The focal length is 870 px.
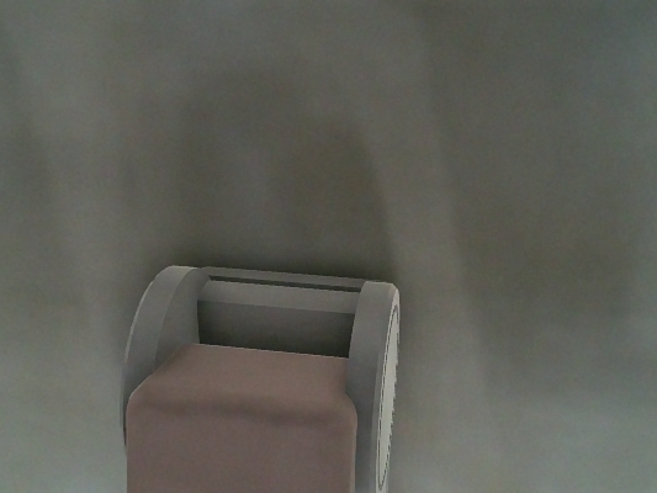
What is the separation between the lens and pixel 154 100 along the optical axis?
4.09 inches

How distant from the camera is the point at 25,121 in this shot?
10.8 cm

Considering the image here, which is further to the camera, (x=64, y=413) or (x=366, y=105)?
(x=64, y=413)

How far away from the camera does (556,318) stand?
107 millimetres

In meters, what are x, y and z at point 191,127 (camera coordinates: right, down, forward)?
(-0.017, -0.014, 0.105)

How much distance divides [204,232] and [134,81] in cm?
2.1

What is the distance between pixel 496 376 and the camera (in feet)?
0.369

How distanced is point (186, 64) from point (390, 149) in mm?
26

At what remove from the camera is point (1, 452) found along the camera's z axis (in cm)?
13.3

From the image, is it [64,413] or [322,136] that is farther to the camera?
[64,413]

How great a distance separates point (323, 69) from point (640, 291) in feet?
0.151

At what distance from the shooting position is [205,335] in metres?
0.105

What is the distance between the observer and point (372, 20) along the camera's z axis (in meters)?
0.096

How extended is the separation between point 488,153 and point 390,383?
2.9cm

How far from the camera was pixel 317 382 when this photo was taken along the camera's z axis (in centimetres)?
8.8

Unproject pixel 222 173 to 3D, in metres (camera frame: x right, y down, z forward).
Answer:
(-0.013, -0.009, 0.107)

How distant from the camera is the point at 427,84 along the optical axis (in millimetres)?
98

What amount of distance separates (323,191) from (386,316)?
2.1cm

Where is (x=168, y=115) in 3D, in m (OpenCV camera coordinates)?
(-0.019, -0.016, 0.104)

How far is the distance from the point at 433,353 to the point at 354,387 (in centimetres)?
2.8
